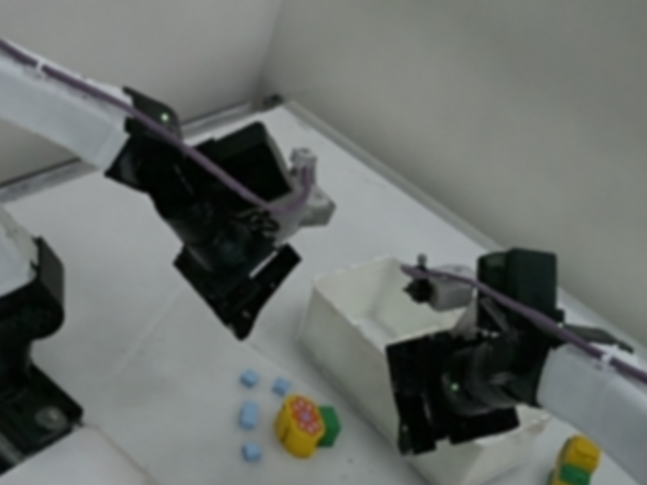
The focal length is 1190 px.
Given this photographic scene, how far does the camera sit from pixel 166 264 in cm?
144.9

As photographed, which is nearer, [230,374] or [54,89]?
[54,89]

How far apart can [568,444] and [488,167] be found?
1.664ft

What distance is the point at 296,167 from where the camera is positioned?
1.17m

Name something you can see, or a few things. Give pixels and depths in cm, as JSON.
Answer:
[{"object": "yellow rounded toy brick", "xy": [302, 417], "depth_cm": 126.2}]

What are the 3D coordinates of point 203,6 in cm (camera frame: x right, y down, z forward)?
(-17.0, -33.4, 168.5)

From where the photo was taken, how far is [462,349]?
107.9cm

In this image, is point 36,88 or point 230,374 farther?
point 230,374

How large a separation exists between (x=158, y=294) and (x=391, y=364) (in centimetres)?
41.4

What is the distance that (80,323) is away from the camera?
1.32 metres

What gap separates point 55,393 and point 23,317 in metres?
0.12

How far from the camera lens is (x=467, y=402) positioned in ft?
3.36

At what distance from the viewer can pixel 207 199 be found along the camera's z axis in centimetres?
107.3

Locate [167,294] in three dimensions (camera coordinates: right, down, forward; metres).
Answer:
(-0.185, 0.062, 1.404)

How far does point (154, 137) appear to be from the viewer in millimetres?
1012

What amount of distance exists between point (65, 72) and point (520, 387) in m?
0.46

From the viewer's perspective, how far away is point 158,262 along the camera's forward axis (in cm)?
144.7
